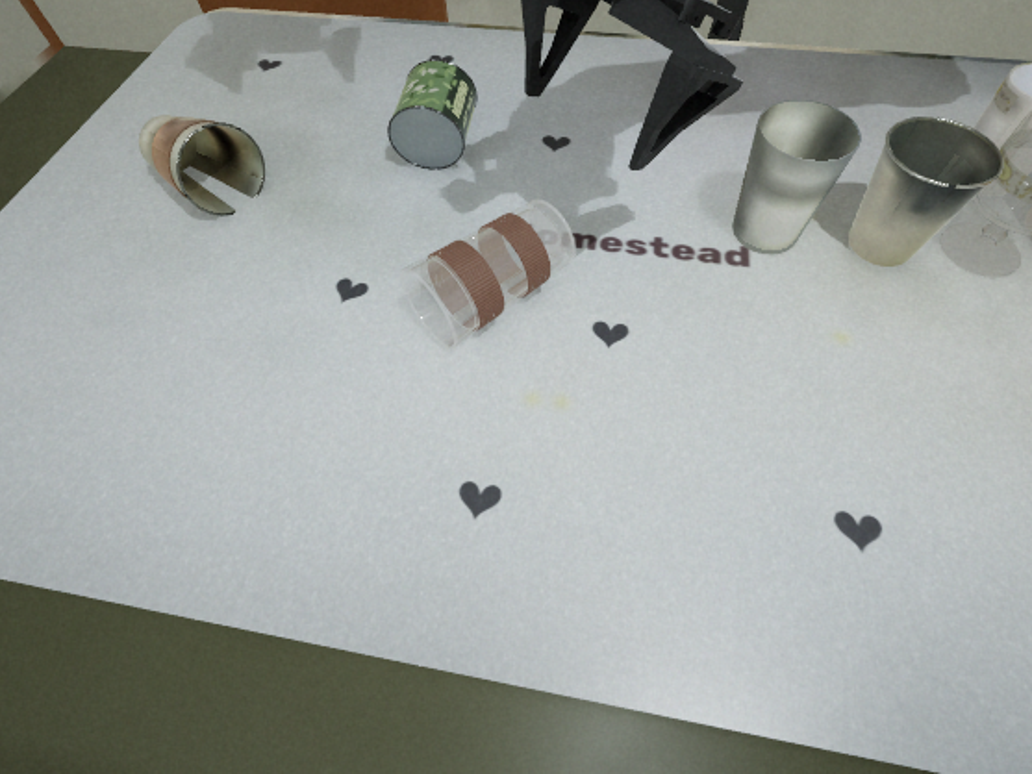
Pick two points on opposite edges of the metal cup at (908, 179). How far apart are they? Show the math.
Actual span ≈ 7.3 cm
Opposite edges: (882, 151), (947, 221)
Span in pixels = sqrt((947 - 882)^2 + (221 - 151)^2) = 96 px
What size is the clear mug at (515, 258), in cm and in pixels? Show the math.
Actual span ≈ 14.3 cm
Opposite edges: (416, 315), (570, 228)
Span in pixels = sqrt((570 - 416)^2 + (315 - 228)^2) = 177 px
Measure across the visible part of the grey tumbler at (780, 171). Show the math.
Actual span ≈ 6.9 cm
Opposite edges: (750, 151), (824, 199)
Span in pixels = sqrt((824 - 750)^2 + (199 - 151)^2) = 88 px
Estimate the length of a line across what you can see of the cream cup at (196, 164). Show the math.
Actual span ≈ 7.8 cm
Opposite edges: (174, 187), (235, 126)
Span in pixels = sqrt((235 - 174)^2 + (187 - 126)^2) = 86 px
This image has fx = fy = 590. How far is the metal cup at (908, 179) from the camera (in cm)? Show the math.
Depth = focal length * actual span / span in pixels = 590 * 7.3 / 96 = 44.9 cm
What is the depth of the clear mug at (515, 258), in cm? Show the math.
Depth = focal length * actual span / span in pixels = 590 * 14.3 / 177 = 47.7 cm
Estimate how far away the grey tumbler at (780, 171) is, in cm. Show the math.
Depth = focal length * actual span / span in pixels = 590 * 6.9 / 88 = 46.3 cm
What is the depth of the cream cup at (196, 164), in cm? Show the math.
Depth = focal length * actual span / span in pixels = 590 * 7.8 / 86 = 53.5 cm
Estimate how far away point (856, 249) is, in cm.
51.1
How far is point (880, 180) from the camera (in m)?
0.456
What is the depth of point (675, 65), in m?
0.323
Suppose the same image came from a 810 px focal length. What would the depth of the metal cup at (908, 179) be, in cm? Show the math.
Depth = focal length * actual span / span in pixels = 810 * 7.3 / 96 = 61.6 cm
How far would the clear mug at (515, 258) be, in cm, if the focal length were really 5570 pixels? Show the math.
Depth = focal length * actual span / span in pixels = 5570 * 14.3 / 177 = 450.0 cm
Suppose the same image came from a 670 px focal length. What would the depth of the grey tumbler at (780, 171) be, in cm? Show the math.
Depth = focal length * actual span / span in pixels = 670 * 6.9 / 88 = 52.5 cm
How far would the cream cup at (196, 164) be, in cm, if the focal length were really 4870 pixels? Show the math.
Depth = focal length * actual span / span in pixels = 4870 * 7.8 / 86 = 441.7 cm
